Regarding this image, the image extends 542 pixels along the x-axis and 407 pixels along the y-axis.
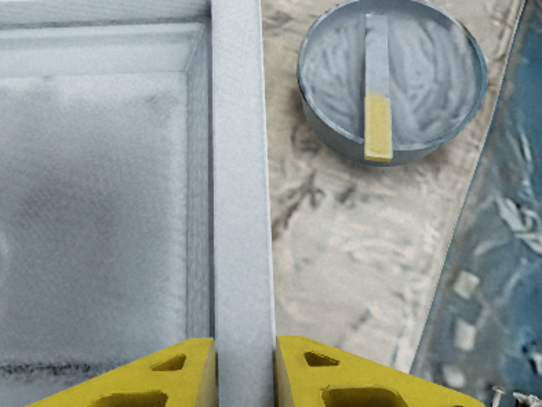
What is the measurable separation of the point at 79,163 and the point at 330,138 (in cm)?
8.0

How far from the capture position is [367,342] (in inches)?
5.89

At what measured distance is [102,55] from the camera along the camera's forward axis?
0.131 metres

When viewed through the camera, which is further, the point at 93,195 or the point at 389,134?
the point at 389,134

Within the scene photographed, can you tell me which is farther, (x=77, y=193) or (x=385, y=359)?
(x=385, y=359)

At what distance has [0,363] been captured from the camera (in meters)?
0.110

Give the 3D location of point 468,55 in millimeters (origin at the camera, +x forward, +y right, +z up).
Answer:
(169, 66, 50)

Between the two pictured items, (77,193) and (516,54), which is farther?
(516,54)

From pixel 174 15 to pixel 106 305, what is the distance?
7.7 cm

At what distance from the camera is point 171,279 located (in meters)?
0.118

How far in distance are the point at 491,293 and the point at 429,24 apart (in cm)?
9.5

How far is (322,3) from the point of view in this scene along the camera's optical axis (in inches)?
7.82

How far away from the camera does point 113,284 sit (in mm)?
117

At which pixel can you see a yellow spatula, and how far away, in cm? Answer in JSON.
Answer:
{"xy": [375, 128], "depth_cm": 15.0}

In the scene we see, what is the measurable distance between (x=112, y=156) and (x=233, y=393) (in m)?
0.071

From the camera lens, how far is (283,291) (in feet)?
0.507

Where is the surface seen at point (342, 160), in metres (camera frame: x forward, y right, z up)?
(0.173, 0.025, 0.015)

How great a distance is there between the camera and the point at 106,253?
0.391 ft
